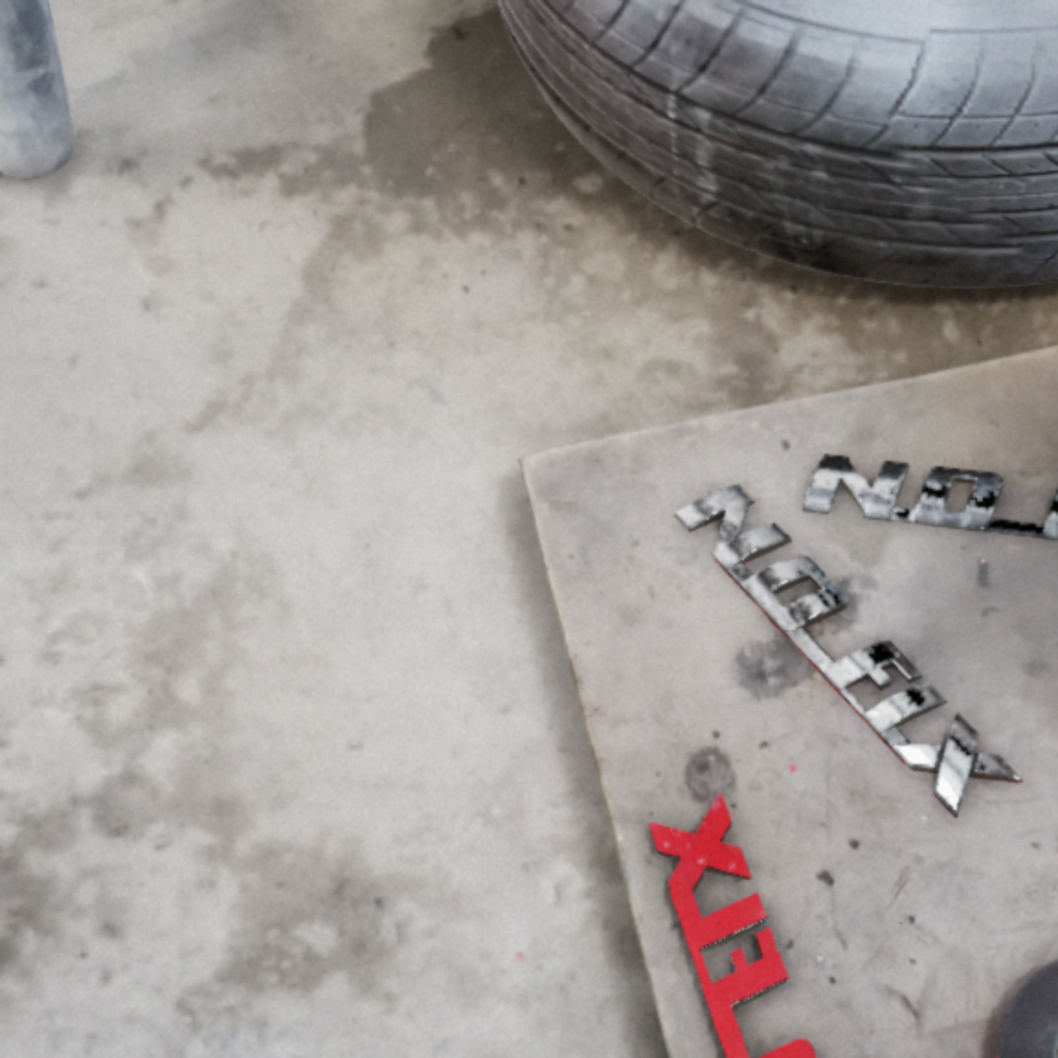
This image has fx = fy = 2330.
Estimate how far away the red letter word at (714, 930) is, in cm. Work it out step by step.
Physical size ≈ 3.7 cm
Opposite edges: (687, 940), (765, 914)
Size in the image = √((765 - 687)² + (940 - 914)²) = 82 px
Depth = focal length × physical size / size in the image = 2330 × 3.7 / 82 = 105.1 cm
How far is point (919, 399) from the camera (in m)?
1.20
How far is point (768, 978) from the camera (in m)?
1.01
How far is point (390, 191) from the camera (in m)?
1.36
